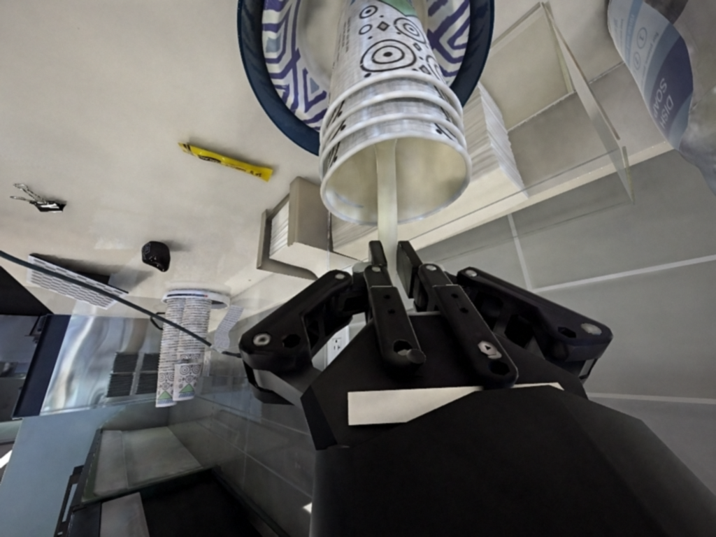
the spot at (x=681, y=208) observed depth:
21.2 centimetres
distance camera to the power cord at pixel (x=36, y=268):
47.5 centimetres
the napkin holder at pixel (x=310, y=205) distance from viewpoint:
38.1 centimetres
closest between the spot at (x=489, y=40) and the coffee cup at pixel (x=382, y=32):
The coffee cup at pixel (x=382, y=32)
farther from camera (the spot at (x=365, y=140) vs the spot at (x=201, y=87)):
The spot at (x=201, y=87)
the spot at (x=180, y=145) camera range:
30.6 centimetres
